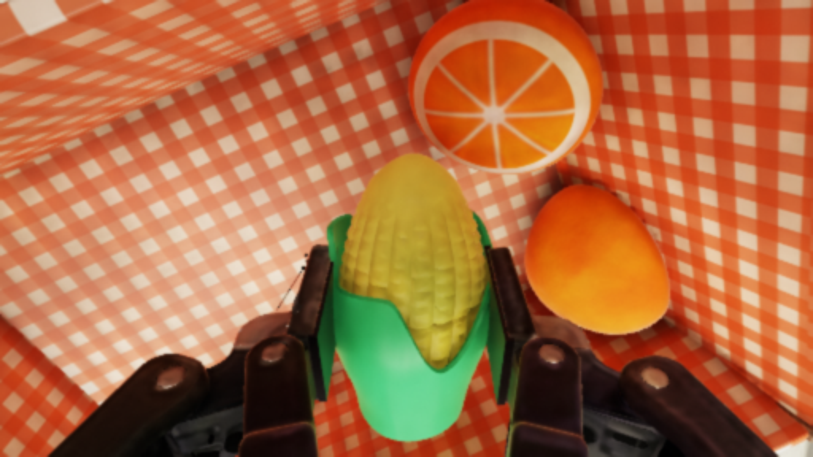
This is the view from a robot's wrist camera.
The halved orange seen at (467,84): lateral and vertical shift needed to align the TCP?
(1) right 16 millimeters, down 47 millimeters
(2) right 16 millimeters, up 47 millimeters
(2) right 16 millimeters, up 47 millimeters
In the approach direction, what's the distance between the fingertips and the halved orange seen at (467,84)?
(1) 22 millimeters
(2) 37 millimeters
(1) 22 millimeters
Estimate how much forward motion is left before the fingertips come level with the orange fruit seen at (626,275).
11 millimeters.
how far left or right do the fingers have to go to be in line with the orange fruit seen at (626,275)
(1) right 69 millimeters
(2) left 69 millimeters
(1) right 69 millimeters
